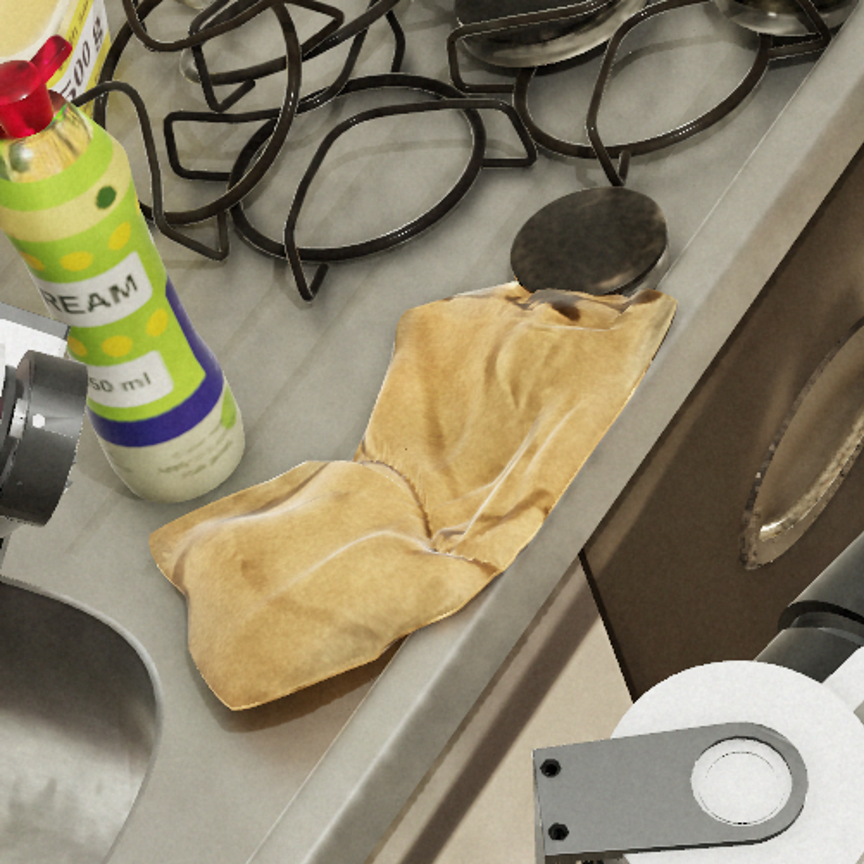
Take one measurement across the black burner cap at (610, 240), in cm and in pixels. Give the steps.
Actual span ≈ 7.8 cm
Edges: (515, 236), (670, 244)
Span in the image = √((670 − 515)² + (244 − 236)²) = 155 px
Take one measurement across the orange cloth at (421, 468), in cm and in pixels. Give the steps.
Actual span ≈ 27.6 cm
Edges: (196, 665), (622, 295)
Span in the image = √((622 − 196)² + (665 − 295)²) = 564 px
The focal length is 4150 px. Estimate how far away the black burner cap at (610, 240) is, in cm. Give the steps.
Distance from the camera = focal length × actual span ÷ span in the image = 4150 × 7.8 ÷ 155 = 208.8 cm
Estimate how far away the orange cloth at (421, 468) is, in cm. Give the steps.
Distance from the camera = focal length × actual span ÷ span in the image = 4150 × 27.6 ÷ 564 = 203.1 cm
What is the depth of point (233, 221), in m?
2.095
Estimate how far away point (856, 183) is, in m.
2.089
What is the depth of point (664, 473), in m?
1.986
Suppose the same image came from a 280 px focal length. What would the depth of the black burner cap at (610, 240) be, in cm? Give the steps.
Distance from the camera = focal length × actual span ÷ span in the image = 280 × 7.8 ÷ 155 = 14.1 cm
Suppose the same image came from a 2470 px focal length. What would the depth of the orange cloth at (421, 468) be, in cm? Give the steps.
Distance from the camera = focal length × actual span ÷ span in the image = 2470 × 27.6 ÷ 564 = 120.9 cm
